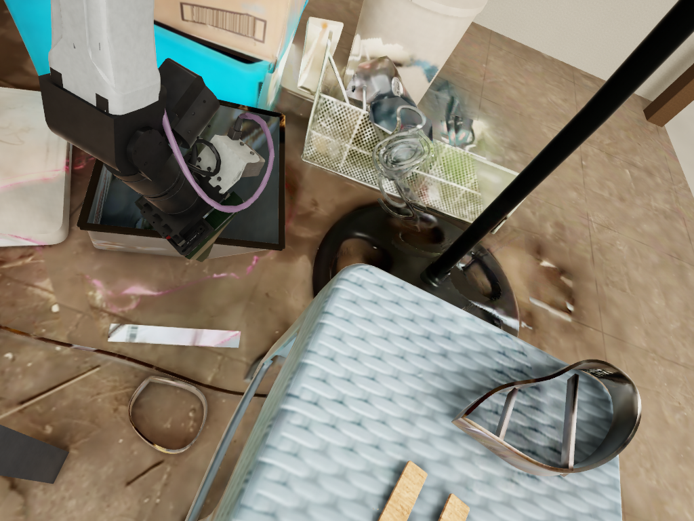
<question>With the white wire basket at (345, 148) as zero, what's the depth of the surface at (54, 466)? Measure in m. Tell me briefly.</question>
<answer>About -0.438 m.</answer>
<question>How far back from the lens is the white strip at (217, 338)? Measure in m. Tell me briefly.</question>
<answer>Roughly 0.748 m from the viewpoint.</answer>
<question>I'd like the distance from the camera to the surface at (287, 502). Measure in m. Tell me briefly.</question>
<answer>Maybe 0.243 m.</answer>
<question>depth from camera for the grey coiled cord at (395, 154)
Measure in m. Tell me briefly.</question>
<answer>Close to 0.815 m.</answer>
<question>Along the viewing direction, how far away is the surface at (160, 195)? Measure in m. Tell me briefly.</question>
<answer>Its depth is about 0.436 m.</answer>
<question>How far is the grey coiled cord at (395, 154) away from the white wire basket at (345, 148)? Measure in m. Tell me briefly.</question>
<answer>About 0.222 m.</answer>
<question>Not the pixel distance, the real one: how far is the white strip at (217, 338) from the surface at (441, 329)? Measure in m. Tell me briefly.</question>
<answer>0.525 m</answer>
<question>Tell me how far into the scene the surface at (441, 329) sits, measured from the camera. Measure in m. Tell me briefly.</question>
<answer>Looks like 0.339 m.</answer>
